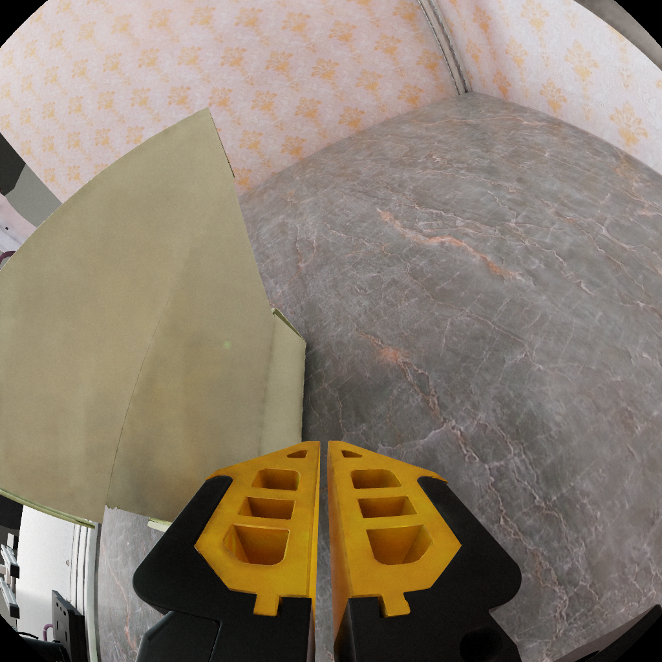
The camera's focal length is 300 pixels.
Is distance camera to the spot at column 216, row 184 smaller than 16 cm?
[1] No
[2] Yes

[2]

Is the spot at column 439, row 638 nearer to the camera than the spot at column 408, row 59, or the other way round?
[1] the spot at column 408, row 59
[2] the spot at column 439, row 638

[2]

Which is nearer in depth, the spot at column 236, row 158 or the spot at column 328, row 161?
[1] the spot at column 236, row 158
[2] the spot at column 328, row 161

[2]

